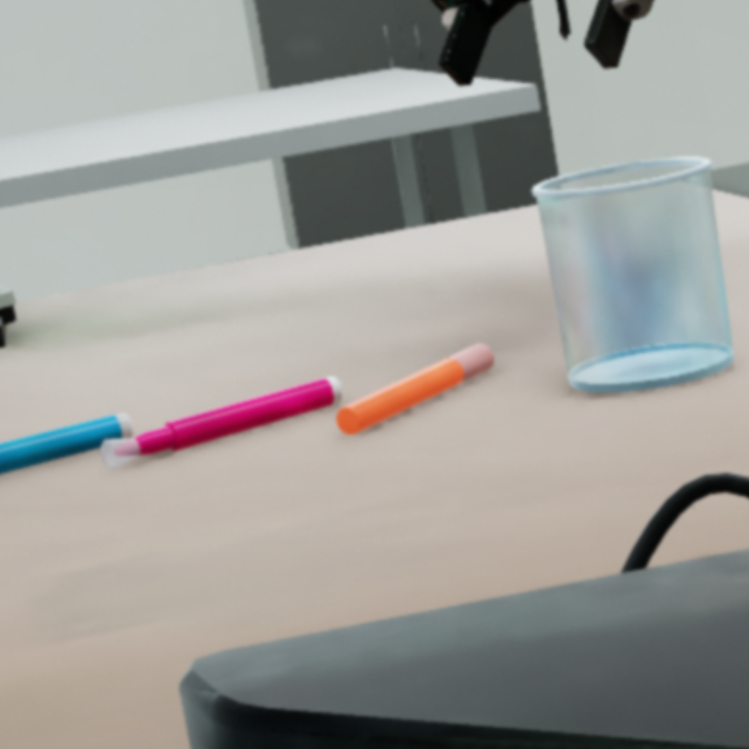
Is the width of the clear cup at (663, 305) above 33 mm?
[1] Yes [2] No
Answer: 1
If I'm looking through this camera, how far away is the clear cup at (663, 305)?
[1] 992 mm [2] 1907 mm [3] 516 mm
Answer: 1
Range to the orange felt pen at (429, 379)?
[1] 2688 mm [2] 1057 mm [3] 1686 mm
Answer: 2
